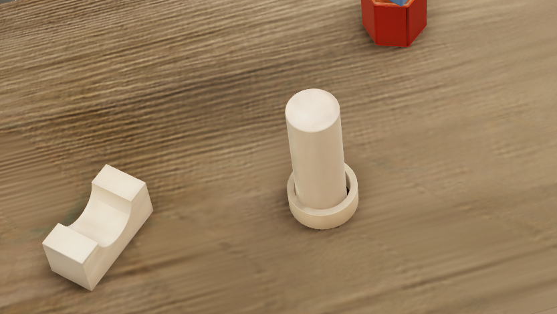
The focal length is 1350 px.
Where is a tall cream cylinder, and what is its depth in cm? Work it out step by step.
Position in the image: (311, 132)
Opposite edges: (290, 152), (342, 146)
Apparent size = √((342 − 290)² + (152 − 146)²) = 52 px
Actual size ≈ 2.9 cm
Distance from the camera = focal length × actual size ÷ apparent size = 1350 × 2.9 ÷ 52 = 75.3 cm
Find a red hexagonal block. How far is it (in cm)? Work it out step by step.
Position in the image: (377, 9)
Opposite edges: (361, 13), (426, 13)
Apparent size = 426 − 361 = 65 px
Actual size ≈ 4.1 cm
Distance from the camera = focal length × actual size ÷ apparent size = 1350 × 4.1 ÷ 65 = 85.2 cm
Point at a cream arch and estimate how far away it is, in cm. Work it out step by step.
Position in the image: (98, 236)
Opposite edges: (60, 275), (135, 178)
Apparent size = √((135 − 60)² + (275 − 178)²) = 123 px
Actual size ≈ 6.8 cm
Distance from the camera = focal length × actual size ÷ apparent size = 1350 × 6.8 ÷ 123 = 74.6 cm
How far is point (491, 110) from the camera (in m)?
0.834
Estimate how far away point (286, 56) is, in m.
0.870
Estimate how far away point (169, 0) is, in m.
0.907
